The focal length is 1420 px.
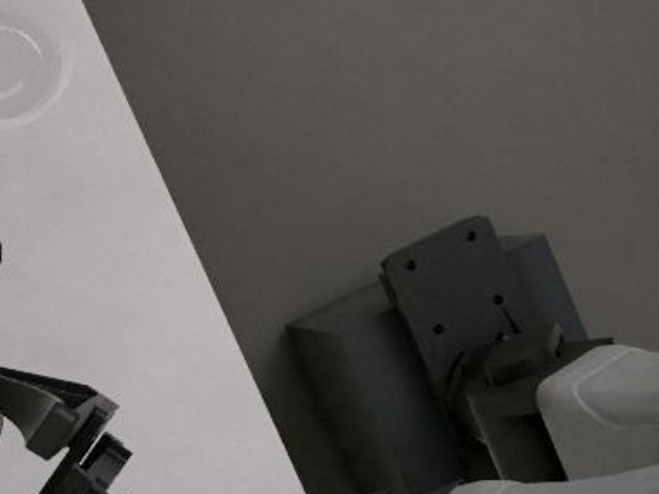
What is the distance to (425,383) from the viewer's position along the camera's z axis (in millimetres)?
824

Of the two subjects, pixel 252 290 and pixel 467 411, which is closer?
pixel 467 411

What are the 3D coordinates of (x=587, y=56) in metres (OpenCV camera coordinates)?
(0.181, -0.134, 1.002)

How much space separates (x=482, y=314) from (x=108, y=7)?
31.7cm

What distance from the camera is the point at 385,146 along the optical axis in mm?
962

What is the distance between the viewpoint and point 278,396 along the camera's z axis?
0.939 metres

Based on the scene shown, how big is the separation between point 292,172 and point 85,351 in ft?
0.753

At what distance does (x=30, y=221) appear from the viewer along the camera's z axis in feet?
2.514

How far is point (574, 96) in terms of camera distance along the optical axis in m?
0.999

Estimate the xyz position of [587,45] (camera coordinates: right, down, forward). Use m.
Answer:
(0.181, -0.141, 1.002)

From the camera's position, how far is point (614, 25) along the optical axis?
3.307 feet

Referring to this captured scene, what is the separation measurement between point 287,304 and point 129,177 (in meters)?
0.196

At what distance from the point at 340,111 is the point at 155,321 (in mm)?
240

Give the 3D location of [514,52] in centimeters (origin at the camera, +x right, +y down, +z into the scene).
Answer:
(12.8, -13.5, 98.8)

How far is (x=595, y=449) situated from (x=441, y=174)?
1.183 ft

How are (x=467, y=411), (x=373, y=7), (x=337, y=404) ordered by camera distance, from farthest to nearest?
(x=373, y=7), (x=337, y=404), (x=467, y=411)

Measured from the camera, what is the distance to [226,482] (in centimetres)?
79.2

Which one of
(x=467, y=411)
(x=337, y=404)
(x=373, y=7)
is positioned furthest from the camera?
(x=373, y=7)

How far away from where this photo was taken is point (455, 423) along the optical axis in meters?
0.808

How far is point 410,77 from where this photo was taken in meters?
0.967

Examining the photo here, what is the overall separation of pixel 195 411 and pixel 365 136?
0.846ft

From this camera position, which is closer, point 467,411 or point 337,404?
point 467,411
